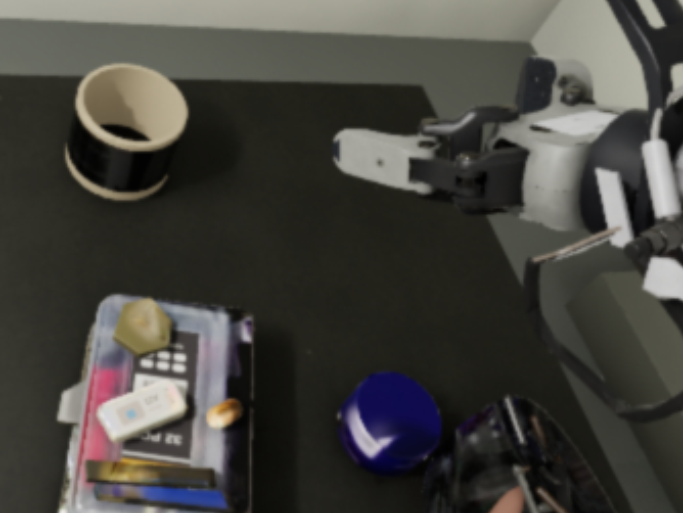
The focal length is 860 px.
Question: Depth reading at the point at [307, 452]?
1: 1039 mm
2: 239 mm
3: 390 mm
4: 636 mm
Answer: 4: 636 mm

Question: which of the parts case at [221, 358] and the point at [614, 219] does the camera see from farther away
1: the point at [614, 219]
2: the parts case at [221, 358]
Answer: 2: the parts case at [221, 358]

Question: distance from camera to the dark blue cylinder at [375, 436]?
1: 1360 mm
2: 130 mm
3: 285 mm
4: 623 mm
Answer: 4: 623 mm

